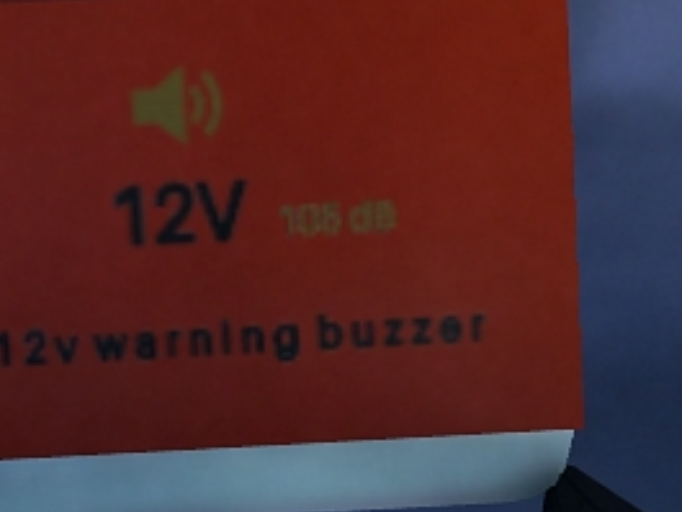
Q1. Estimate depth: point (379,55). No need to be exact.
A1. 4 in

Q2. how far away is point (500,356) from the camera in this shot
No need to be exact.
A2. 4 in

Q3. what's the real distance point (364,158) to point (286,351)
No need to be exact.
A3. 1 in

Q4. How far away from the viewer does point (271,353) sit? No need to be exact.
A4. 4 in

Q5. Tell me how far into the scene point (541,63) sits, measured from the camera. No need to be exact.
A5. 4 in

